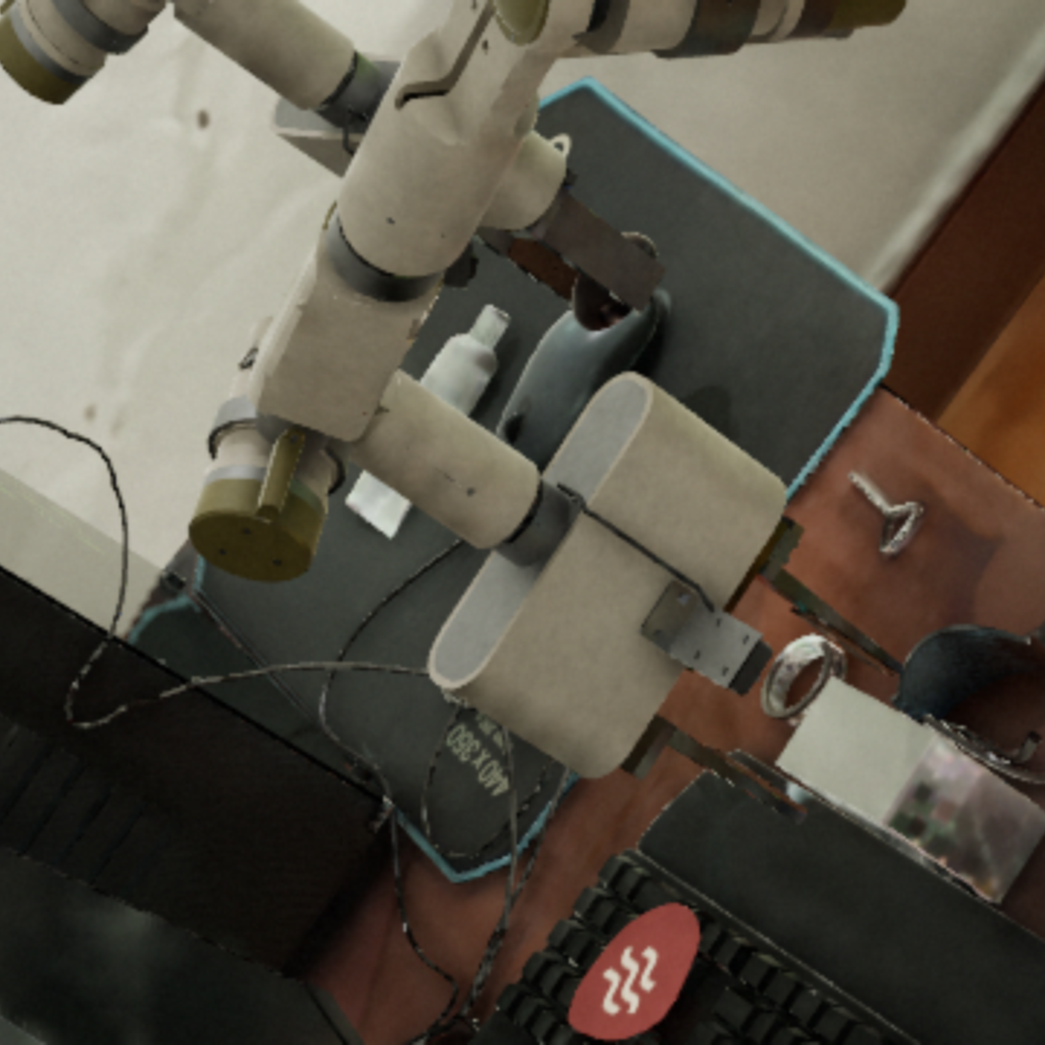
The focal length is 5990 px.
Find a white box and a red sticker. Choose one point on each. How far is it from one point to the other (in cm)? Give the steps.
White box: at (840, 753), depth: about 261.5 cm
Red sticker: at (645, 947), depth: about 272.3 cm
Gap in the image plane: about 12.4 cm
Depth gap = 272.3 - 261.5 = 10.8 cm
Straight-line distance = sqrt(gap in the image plane^2 + depth gap^2) = sqrt(12.4^2 + 10.8^2) = 16.4 cm
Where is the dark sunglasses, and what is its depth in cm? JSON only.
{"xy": [950, 654], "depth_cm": 268.2}
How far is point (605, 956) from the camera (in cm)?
274.1
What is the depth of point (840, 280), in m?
2.960
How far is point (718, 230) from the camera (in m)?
3.065
